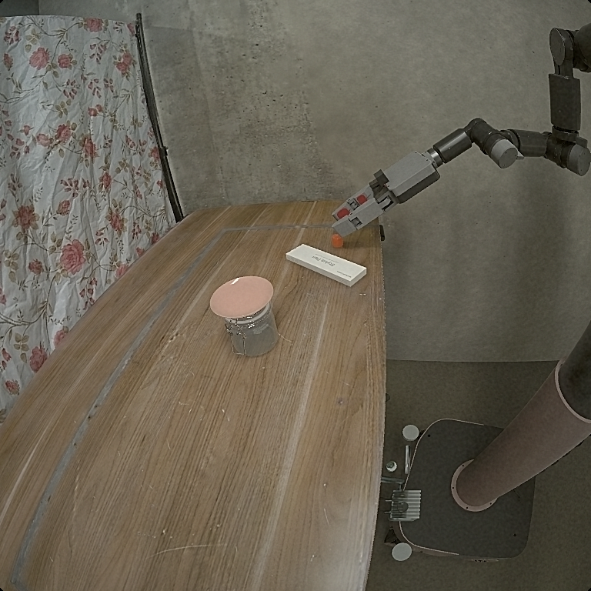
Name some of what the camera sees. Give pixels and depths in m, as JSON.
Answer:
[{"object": "pink disc", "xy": [239, 298], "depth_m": 0.434}, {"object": "long white box", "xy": [335, 266], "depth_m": 0.608}]

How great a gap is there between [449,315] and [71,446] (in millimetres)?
1385

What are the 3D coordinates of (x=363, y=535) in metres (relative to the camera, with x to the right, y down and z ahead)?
(0.074, 0.259, 0.227)

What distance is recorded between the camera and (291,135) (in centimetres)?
86.9

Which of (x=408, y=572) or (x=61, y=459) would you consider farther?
(x=408, y=572)

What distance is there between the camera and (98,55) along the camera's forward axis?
500mm

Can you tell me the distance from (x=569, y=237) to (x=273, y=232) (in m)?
1.20

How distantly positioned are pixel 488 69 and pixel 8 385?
5.058 ft

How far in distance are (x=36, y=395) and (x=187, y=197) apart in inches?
37.16

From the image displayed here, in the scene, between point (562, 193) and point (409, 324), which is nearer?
point (562, 193)

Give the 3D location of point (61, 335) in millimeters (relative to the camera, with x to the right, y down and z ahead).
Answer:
(-594, 100, 551)

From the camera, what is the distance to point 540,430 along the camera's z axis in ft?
1.16

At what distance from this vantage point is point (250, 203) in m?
1.07

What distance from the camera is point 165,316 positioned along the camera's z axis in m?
0.57

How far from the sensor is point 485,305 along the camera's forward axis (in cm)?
109.4

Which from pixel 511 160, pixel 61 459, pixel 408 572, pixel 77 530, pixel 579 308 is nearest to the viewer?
pixel 77 530

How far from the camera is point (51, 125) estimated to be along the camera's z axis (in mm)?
433

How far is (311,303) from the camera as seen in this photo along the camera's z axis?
1.794 ft
